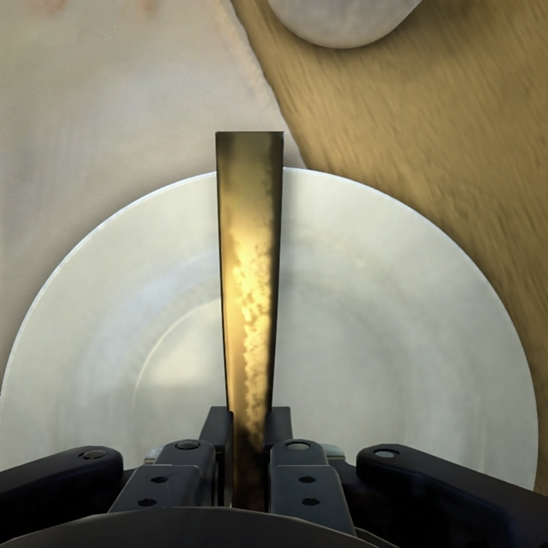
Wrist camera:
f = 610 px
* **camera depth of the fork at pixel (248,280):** 16.9 cm.
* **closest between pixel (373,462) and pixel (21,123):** Pixel (373,462).
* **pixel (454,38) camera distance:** 21.6 cm.
